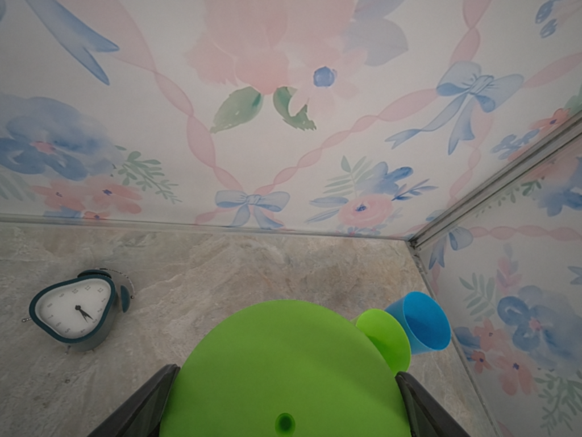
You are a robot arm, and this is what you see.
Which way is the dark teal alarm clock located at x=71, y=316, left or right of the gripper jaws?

Relative to the gripper, the dark teal alarm clock is on the left.

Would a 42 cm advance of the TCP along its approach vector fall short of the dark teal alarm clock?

no

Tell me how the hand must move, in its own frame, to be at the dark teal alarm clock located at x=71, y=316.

The TCP reaches the dark teal alarm clock located at x=71, y=316 after a tool-frame translation of 27.4 cm to the left, 15.2 cm down and 19.5 cm forward.

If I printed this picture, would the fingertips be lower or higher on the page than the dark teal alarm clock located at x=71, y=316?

In the picture, the fingertips appear lower than the dark teal alarm clock located at x=71, y=316.

